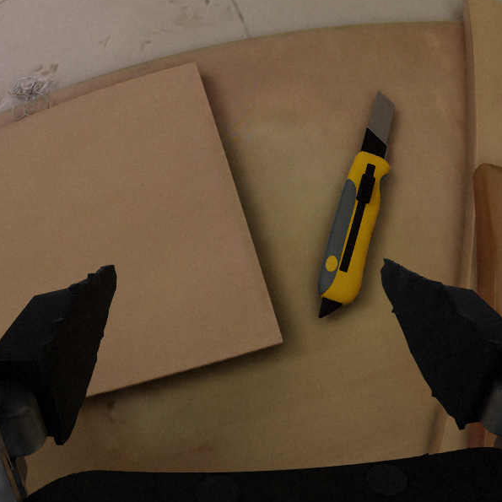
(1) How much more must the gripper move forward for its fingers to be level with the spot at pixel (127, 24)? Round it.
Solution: ~0.35 m.
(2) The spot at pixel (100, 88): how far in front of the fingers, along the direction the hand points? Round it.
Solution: ~0.29 m.
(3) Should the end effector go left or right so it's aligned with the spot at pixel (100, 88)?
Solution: Left.
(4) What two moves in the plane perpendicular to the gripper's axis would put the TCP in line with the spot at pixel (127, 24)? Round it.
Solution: Left 0.11 m; up 0.14 m.
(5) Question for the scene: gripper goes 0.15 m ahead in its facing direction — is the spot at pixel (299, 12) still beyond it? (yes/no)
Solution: Yes.
